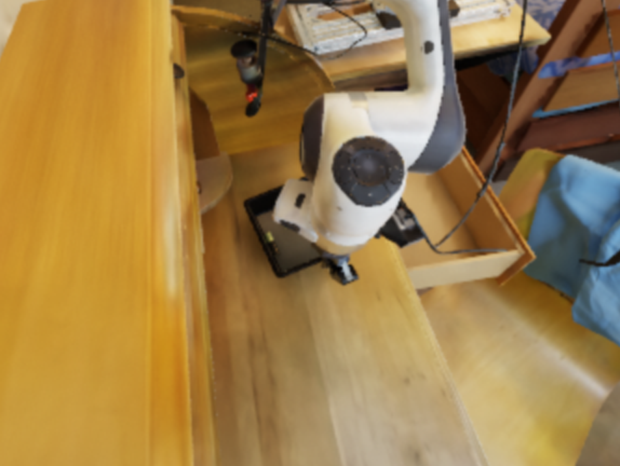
Input: Tell me which of the spot at (522, 340) and the spot at (310, 211) sits nearer to the lens.
Output: The spot at (310, 211).
Input: The spot at (425, 178) and the spot at (250, 405): which of them is farther from the lens?
Output: The spot at (425, 178).
Input: Any idea how far the spot at (522, 340) is from the spot at (453, 435)? Roughly is fine. Spell it out.
Output: Fifty-two centimetres.
Input: What depth does the camera see the spot at (453, 435) at? Roughly is fine. Spell it out.
Output: Sixty-six centimetres.
